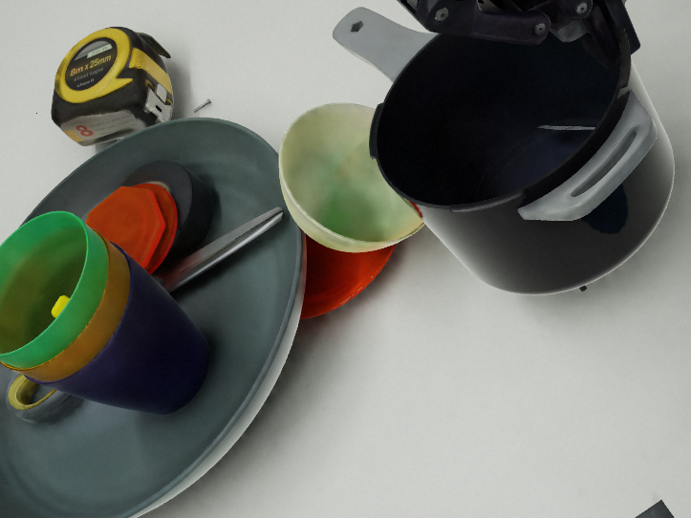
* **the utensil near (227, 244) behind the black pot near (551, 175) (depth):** 19 centimeters
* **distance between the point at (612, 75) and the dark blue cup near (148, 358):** 26 centimeters
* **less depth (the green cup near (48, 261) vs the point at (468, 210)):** the point at (468, 210)
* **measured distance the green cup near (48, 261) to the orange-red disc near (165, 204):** 9 centimeters
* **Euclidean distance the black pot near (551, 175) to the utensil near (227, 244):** 24 centimeters
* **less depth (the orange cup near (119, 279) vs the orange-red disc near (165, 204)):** the orange cup
